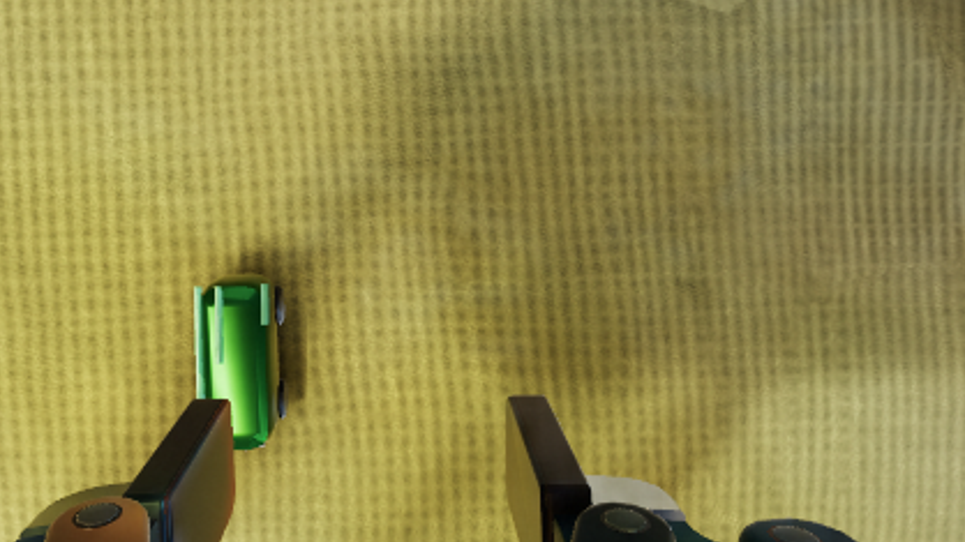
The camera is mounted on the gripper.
With respect to the gripper, is pixel (84, 183) located on the left or on the right?
Answer: left
Find the offset of pixel (497, 271) from the fingertip point, expressed in the gripper frame.
Answer: 4.3cm to the right, then 0.6cm up, then 13.3cm forward
Wrist camera view: which way, up or down, to aim the gripper at pixel (84, 183)?
Answer: up
How much more must the gripper move forward for its fingers to be level with the green toy near (238, 377)?
Answer: 10.3cm
How far is pixel (84, 183) from me, looking through this camera?
Answer: 26.8cm
Q: lateral offset of the green toy near (238, 377) from the end effector's fingertips.
Answer: 4.7cm to the left
Left or right: where is pixel (225, 347) relative to the jaws?
Answer: left
